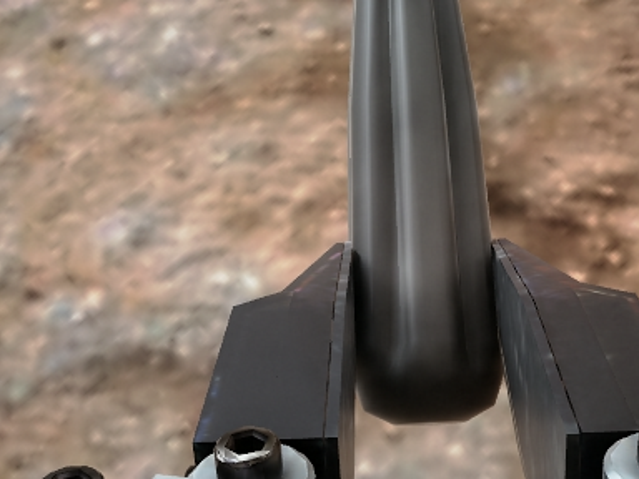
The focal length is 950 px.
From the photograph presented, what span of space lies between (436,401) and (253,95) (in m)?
0.11

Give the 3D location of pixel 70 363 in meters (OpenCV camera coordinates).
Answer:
(-0.050, 0.025, 0.193)

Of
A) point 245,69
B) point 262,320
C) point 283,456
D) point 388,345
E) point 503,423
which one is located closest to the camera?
point 283,456

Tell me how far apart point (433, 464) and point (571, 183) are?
65 mm

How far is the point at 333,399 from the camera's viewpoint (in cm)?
8.6

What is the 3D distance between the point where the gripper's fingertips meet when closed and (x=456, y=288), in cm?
1.5

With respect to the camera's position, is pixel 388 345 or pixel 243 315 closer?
pixel 243 315

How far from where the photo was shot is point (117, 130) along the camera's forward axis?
8.18 inches

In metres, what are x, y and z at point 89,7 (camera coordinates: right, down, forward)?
(-0.052, -0.053, 0.217)

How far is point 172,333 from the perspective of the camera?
194mm

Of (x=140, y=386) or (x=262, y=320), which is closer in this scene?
(x=262, y=320)

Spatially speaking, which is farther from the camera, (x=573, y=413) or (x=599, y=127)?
(x=599, y=127)

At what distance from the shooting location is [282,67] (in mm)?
210

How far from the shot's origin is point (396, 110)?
13.2cm

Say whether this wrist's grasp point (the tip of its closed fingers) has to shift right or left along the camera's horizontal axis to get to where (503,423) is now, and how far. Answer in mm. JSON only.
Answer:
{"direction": "right", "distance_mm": 21}

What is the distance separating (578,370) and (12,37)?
16.9 centimetres

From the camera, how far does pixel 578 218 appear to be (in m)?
0.19

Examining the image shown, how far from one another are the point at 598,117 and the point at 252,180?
0.247 ft

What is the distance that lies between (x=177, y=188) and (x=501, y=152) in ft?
0.23

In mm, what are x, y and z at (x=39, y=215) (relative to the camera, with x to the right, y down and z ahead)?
(-59, -5, 203)

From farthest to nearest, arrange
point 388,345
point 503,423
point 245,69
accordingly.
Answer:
1. point 245,69
2. point 503,423
3. point 388,345

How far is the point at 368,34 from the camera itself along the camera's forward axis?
13.7 centimetres

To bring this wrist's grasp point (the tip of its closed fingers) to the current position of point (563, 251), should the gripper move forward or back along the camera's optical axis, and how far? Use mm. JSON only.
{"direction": "forward", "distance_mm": 54}

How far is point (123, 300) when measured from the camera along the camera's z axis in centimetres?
19.6

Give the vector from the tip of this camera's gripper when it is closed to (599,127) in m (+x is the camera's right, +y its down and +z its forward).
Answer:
(0.045, -0.027, 0.061)

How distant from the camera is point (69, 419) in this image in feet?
0.62
